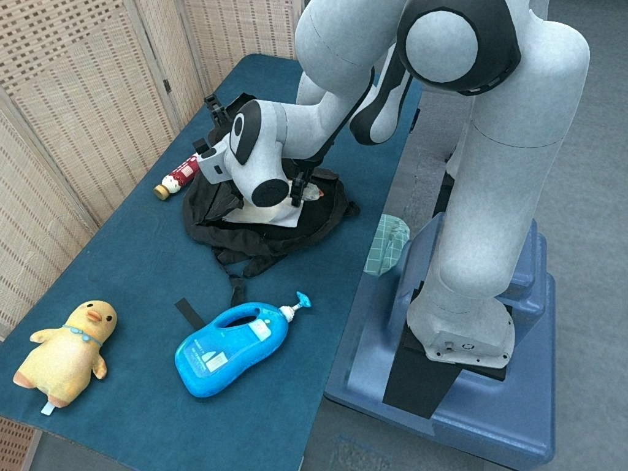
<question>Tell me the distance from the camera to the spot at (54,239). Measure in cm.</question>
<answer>117.4 cm</answer>
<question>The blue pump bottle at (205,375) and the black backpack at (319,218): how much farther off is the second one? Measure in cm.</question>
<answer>29.5 cm</answer>
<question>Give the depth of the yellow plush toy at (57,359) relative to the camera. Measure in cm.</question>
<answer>80.3 cm</answer>
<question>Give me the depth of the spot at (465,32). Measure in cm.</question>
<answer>36.4 cm</answer>
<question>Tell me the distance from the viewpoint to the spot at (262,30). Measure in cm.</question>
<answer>159.1 cm</answer>
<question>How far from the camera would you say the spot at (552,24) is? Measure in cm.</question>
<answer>42.5 cm</answer>
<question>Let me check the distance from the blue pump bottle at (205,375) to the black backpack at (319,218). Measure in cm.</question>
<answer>48.8 cm</answer>
